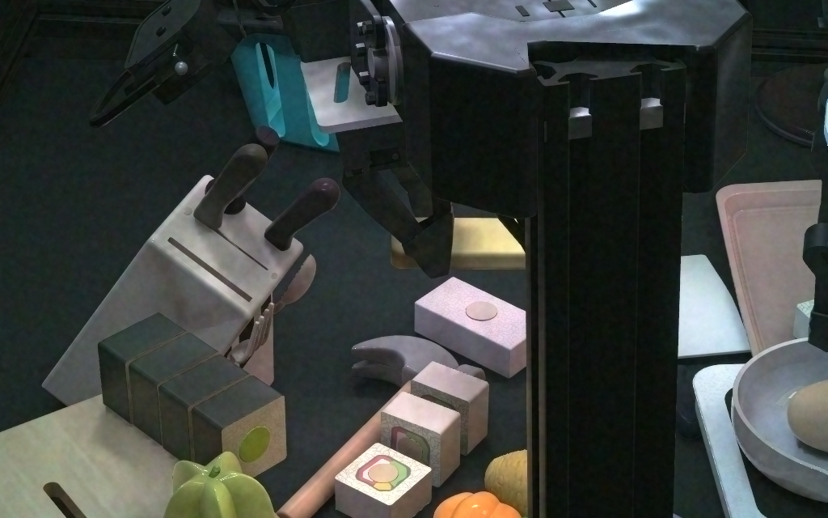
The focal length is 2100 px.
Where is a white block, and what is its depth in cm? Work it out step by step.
Location: (458, 309)
Opposite edges: (460, 354), (490, 294)
Size in the image = sqrt((490 - 460)**2 + (354 - 294)**2) = 67 px
Real size ~ 4.1 cm
Depth = focal length * real size / size in the image = 2100 * 4.1 / 67 = 128.5 cm
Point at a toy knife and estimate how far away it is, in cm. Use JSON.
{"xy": [319, 202], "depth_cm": 108.1}
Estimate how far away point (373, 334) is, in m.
1.23
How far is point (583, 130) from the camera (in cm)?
55.8
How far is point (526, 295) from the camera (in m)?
0.60
